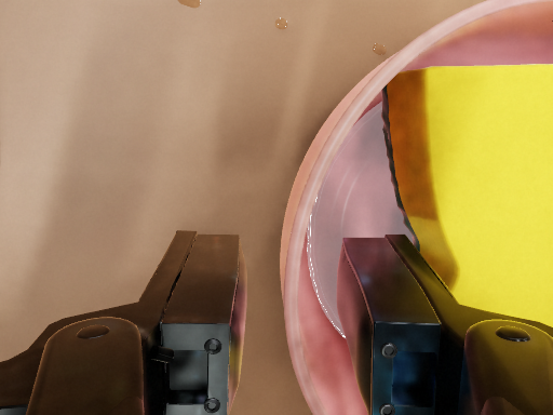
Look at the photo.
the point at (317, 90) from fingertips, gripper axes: Right: 0.4 inches, up: 1.7 inches, forward: 1.9 inches.
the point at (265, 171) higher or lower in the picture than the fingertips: Higher.
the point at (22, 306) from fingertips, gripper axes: Left: 3.1 inches, down: 0.8 inches, forward: 0.9 inches.
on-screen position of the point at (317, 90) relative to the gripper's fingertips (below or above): Above.
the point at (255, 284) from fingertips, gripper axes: Left: 0.4 inches, down: 0.8 inches, forward: 1.7 inches.
